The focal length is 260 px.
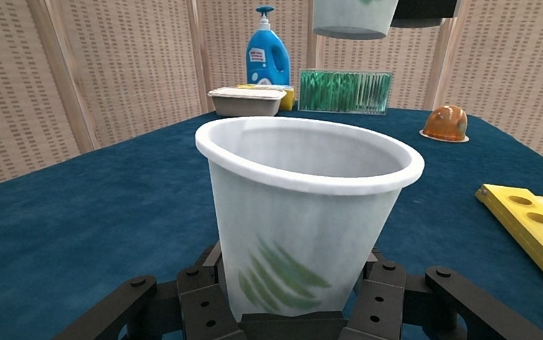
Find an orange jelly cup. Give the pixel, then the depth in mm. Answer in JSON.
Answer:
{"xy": [447, 122], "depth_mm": 475}

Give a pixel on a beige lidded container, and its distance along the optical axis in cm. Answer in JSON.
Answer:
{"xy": [232, 90], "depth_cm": 67.5}

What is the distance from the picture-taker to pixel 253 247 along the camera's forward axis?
7.6 centimetres

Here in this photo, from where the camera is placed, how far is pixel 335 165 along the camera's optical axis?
0.12 meters

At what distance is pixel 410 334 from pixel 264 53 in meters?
0.80

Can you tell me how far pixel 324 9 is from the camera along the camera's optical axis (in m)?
0.17

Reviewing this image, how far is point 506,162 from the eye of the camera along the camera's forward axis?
38.3 centimetres

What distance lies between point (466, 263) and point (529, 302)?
40 mm

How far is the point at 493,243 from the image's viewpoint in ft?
0.69

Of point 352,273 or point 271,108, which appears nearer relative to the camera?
point 352,273

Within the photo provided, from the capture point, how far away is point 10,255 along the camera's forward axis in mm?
208

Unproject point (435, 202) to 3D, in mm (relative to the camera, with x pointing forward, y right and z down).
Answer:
(274, 181, 36)

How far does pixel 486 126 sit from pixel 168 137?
706mm

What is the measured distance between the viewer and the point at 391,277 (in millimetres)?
92

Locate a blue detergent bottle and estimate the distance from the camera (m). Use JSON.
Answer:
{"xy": [272, 57], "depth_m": 0.802}

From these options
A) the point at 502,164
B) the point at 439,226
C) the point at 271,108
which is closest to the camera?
the point at 439,226

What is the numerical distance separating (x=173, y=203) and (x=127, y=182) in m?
0.09

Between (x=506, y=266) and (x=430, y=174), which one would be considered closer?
(x=506, y=266)

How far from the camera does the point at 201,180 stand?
0.33 metres

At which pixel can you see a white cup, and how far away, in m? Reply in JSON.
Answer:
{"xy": [290, 197], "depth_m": 0.061}

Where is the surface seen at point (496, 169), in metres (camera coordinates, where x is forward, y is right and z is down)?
(0.356, 0.326, 0.000)
